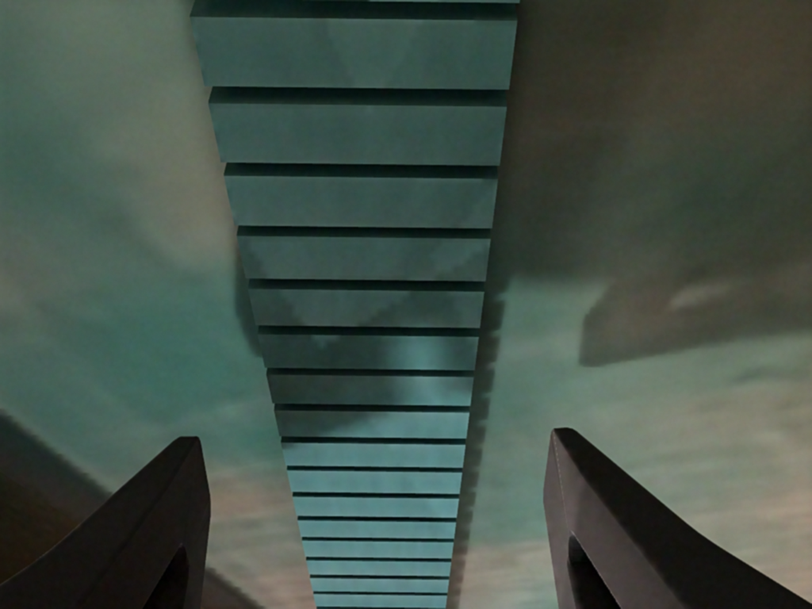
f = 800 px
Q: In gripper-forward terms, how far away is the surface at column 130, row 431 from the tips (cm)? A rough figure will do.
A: 3
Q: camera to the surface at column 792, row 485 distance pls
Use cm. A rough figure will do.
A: 16
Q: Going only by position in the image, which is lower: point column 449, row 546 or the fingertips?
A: point column 449, row 546
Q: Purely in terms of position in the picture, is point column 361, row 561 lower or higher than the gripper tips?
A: lower
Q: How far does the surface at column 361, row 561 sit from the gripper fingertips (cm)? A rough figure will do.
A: 4
